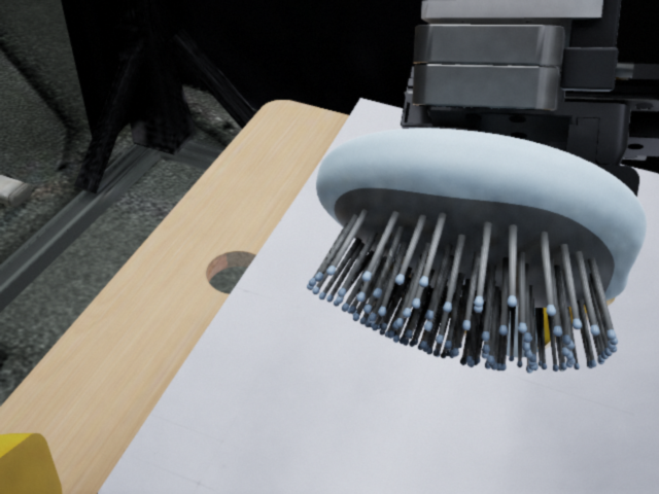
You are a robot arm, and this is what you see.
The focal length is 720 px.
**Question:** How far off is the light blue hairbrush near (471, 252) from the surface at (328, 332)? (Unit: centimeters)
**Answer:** 36.1

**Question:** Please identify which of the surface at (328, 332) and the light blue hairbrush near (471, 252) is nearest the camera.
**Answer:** light blue hairbrush near (471, 252)

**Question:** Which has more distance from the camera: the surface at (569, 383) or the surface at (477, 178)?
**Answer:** surface at (569, 383)

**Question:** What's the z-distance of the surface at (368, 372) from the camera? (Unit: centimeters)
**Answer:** 47.9

